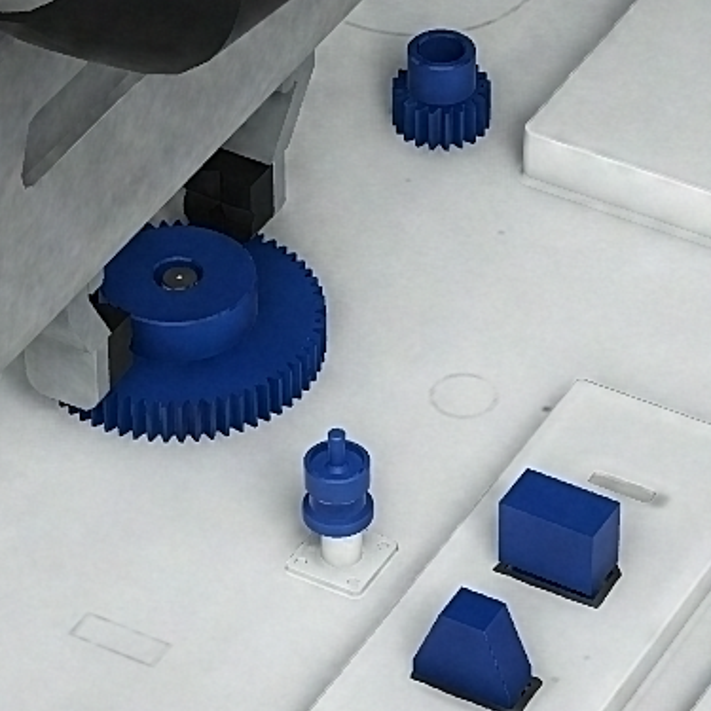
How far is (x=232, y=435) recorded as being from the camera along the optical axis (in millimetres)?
955

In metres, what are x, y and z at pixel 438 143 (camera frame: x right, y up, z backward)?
(0.019, 0.049, -1.031)

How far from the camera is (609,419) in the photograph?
0.944m

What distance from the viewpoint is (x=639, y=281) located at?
99.3 cm

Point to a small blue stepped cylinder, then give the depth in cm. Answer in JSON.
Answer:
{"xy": [344, 488], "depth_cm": 90.4}

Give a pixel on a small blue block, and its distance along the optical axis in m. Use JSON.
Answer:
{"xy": [501, 666], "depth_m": 0.874}

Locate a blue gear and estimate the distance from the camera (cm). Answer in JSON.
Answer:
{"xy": [444, 97], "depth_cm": 102.4}

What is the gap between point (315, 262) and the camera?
39.33 inches

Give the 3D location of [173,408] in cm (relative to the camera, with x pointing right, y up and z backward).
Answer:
(-3.8, -1.1, -95.0)

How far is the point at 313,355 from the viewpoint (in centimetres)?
96.3

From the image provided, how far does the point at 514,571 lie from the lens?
90.9 cm

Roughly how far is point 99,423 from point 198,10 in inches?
10.00

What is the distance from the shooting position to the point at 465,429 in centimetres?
95.5

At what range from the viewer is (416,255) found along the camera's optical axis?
1001mm

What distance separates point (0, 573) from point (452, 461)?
98 mm
